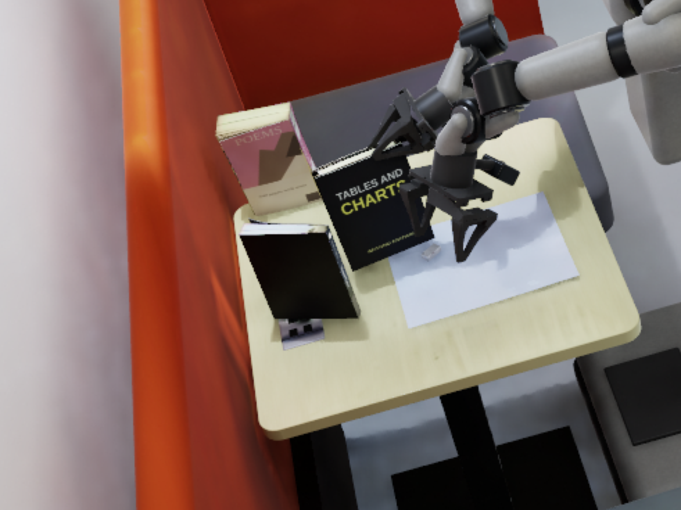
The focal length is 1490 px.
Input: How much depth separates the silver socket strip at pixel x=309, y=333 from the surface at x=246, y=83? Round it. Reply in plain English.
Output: Seen from the camera, the surface at x=246, y=83 lies further off than the silver socket strip at pixel x=309, y=333 by about 0.9 meters.
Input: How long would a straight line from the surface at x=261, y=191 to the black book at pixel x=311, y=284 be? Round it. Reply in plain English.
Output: The straight-line distance between the surface at x=261, y=191 and the black book at pixel x=311, y=284 is 0.3 meters.
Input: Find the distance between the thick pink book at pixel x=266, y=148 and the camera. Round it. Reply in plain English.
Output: The depth at the thick pink book at pixel x=266, y=148 is 2.5 meters.
